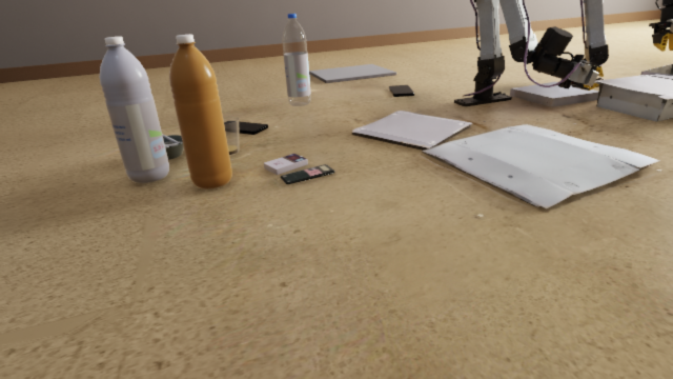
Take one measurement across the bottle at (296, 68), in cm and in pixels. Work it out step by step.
Real size ~ 31.6 cm
Endpoints: (292, 13), (299, 106)
Apparent size = sqrt((299 - 292)**2 + (106 - 13)**2) = 93 px
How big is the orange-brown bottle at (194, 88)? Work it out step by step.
Real size ~ 31.5 cm
Endpoints: (183, 34), (215, 188)
Apparent size = sqrt((215 - 183)**2 + (188 - 34)**2) = 157 px
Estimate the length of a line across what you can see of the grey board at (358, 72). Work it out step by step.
Real size ~ 36.0 cm
Endpoints: (315, 77), (386, 69)
Apparent size = sqrt((386 - 315)**2 + (77 - 69)**2) = 71 px
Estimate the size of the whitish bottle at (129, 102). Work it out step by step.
Real size ~ 31.4 cm
Endpoints: (112, 36), (151, 181)
Apparent size = sqrt((151 - 112)**2 + (181 - 36)**2) = 150 px
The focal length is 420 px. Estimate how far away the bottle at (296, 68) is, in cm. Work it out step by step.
Distance = focal length * real size / apparent size = 420 * 31.6 / 93 = 142.7 cm
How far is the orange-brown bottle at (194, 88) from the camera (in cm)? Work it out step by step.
Distance = focal length * real size / apparent size = 420 * 31.5 / 157 = 84.3 cm
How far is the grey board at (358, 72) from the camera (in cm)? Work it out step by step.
Distance = focal length * real size / apparent size = 420 * 36.0 / 71 = 213.0 cm
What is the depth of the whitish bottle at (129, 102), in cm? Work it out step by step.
Distance = focal length * real size / apparent size = 420 * 31.4 / 150 = 87.9 cm
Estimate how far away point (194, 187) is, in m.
0.937
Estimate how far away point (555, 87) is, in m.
1.503
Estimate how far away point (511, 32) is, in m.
1.307
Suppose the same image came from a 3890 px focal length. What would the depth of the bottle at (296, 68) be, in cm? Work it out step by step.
Distance = focal length * real size / apparent size = 3890 * 31.6 / 93 = 1321.8 cm
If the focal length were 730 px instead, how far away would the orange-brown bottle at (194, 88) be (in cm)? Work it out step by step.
Distance = focal length * real size / apparent size = 730 * 31.5 / 157 = 146.5 cm
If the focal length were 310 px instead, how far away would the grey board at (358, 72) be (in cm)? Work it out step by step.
Distance = focal length * real size / apparent size = 310 * 36.0 / 71 = 157.2 cm
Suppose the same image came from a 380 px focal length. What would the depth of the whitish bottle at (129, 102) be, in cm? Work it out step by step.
Distance = focal length * real size / apparent size = 380 * 31.4 / 150 = 79.5 cm
